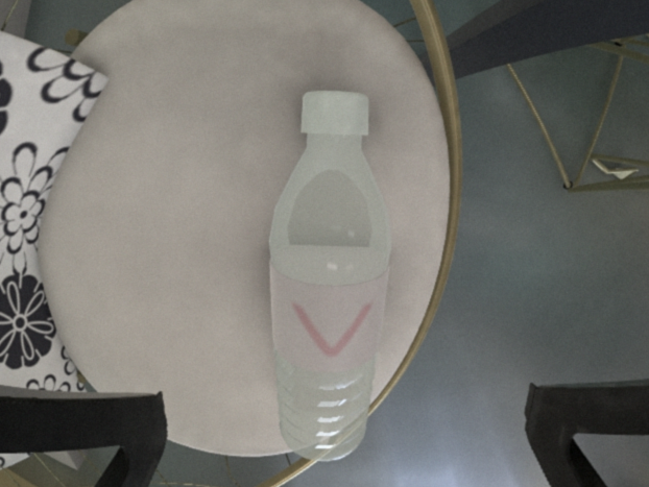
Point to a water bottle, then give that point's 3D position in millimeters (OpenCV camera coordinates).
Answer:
(320,338), at (-2, 47, 166)

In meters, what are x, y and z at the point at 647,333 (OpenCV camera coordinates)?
(1.196, 0.332, 0.831)

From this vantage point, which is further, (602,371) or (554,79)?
(602,371)

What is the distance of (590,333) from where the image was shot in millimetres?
820

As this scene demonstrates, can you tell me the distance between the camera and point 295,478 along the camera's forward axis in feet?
3.42

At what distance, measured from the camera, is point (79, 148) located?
18.6cm

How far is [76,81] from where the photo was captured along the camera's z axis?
6.20 inches

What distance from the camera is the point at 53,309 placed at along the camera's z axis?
0.23 m

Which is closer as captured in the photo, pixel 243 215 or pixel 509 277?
pixel 243 215

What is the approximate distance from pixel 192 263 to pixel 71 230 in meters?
0.10

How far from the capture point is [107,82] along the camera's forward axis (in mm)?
172

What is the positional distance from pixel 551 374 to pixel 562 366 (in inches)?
1.85

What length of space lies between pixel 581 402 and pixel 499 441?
1.29 metres

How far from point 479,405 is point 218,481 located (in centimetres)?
101.7

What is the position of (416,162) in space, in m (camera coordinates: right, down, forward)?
(0.054, -0.047, 0.190)

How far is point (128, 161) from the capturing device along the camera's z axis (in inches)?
7.42

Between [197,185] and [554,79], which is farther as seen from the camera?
[554,79]

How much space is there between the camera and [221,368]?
241mm
